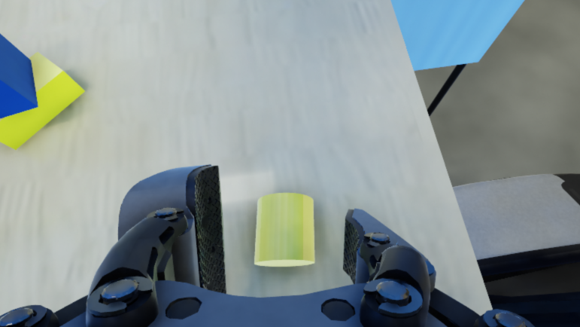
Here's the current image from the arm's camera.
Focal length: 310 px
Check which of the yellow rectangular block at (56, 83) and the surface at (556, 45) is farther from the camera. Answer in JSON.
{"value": "surface at (556, 45)"}
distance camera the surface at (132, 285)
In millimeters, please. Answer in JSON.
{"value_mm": 50}
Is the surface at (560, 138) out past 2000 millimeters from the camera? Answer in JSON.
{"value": false}
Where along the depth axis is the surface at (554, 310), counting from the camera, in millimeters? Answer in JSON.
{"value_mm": 451}
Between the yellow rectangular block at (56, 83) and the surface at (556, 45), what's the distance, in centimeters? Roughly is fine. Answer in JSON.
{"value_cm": 153}
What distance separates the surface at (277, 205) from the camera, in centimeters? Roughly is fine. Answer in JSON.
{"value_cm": 15}
